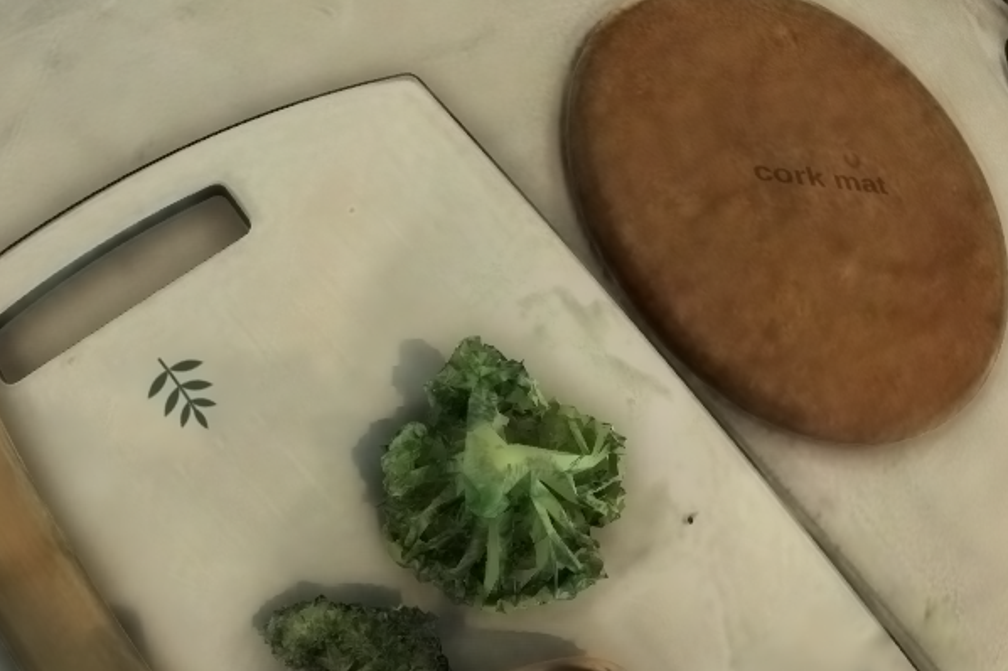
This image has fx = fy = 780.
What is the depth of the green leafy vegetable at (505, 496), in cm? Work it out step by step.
Real span: about 5.2 cm
Edge pixels: (407, 424), (605, 570)
Apparent span = sqrt((605 - 407)^2 + (570 - 424)^2) = 246 px
Depth = focal length * real span / apparent span = 780 * 5.2 / 246 = 16.5 cm
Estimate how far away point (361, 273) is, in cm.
19.9
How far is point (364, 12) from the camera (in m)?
0.248
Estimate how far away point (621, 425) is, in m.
0.195
